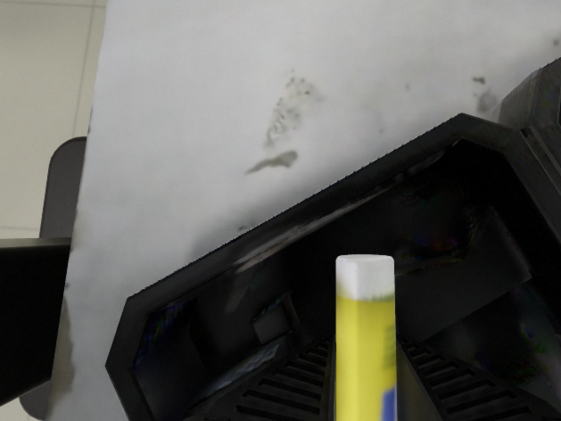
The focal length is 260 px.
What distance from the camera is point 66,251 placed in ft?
1.190

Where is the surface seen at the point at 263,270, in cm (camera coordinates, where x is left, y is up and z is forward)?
(0.4, -2.6, 11.7)

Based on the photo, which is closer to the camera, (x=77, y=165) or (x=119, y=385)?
(x=119, y=385)

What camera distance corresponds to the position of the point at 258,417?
0.184ft

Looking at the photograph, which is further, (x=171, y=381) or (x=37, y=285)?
(x=37, y=285)

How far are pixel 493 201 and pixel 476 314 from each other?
4.8 centimetres

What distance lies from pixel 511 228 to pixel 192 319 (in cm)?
13.4

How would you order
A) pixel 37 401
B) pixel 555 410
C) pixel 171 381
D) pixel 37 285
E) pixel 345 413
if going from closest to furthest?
pixel 555 410
pixel 345 413
pixel 171 381
pixel 37 285
pixel 37 401

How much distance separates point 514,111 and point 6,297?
0.415 m

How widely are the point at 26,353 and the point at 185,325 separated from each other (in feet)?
1.004

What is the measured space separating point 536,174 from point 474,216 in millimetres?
29

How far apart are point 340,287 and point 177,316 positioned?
0.210 ft

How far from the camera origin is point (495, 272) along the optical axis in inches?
3.29

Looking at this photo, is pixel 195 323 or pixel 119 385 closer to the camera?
pixel 119 385

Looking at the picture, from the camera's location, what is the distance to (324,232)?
112 mm

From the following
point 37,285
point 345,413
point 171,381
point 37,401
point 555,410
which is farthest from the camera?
point 37,401

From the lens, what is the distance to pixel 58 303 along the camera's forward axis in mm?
355

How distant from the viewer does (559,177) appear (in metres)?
0.068

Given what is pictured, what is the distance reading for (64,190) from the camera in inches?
26.35

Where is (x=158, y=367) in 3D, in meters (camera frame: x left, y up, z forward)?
(0.037, -0.053, 0.101)

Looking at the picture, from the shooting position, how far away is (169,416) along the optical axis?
9.5cm

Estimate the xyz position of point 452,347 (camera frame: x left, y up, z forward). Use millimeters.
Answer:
(-73, -57, 96)

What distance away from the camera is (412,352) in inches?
2.82
